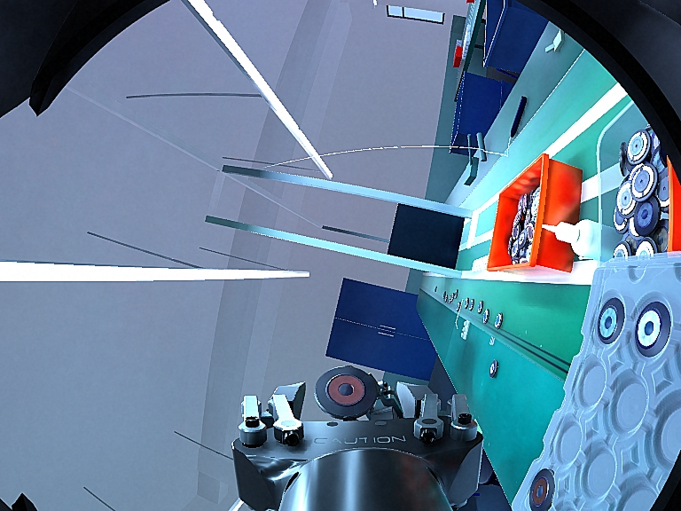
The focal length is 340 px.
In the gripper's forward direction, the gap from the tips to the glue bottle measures 0.14 m.
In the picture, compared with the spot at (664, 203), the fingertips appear lower.
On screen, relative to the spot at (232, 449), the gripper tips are higher.
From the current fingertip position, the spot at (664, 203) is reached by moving 0.34 m to the right, 0.15 m up and 0.01 m forward.
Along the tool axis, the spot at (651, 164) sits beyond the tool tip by 0.03 m.
